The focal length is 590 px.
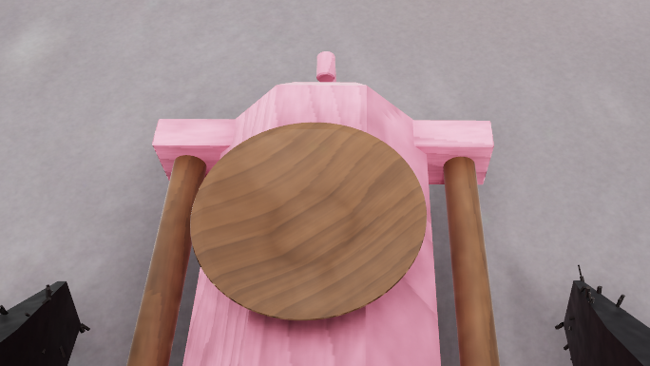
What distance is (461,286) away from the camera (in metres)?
0.108

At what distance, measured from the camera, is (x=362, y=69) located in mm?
195

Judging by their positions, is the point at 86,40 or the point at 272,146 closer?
the point at 272,146

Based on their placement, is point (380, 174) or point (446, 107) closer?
point (380, 174)

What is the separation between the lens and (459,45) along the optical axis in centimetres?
20.0

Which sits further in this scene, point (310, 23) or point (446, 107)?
point (310, 23)

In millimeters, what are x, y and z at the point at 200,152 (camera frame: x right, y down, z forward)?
(-26, -6, 128)

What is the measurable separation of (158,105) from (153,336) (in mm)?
101

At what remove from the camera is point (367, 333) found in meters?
0.089

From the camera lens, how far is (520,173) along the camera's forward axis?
0.549 feet

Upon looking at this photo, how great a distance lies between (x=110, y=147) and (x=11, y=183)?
0.093ft

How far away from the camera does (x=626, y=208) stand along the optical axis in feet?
0.519

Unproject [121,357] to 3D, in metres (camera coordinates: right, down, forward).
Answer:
(-0.048, 0.042, 0.142)

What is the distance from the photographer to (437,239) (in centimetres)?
15.6

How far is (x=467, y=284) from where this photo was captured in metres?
0.108

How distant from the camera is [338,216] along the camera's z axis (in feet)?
0.326

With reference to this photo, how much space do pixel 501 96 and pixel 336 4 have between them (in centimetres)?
7.0

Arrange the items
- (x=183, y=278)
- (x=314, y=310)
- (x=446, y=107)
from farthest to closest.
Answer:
(x=446, y=107)
(x=183, y=278)
(x=314, y=310)

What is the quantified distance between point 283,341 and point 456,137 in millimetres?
59

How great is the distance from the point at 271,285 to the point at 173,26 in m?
0.149

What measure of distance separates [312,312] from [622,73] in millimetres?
154

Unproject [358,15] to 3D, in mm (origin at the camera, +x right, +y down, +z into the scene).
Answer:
(12, -59, 212)

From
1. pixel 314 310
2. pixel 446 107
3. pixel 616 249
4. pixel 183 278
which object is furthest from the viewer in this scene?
pixel 446 107
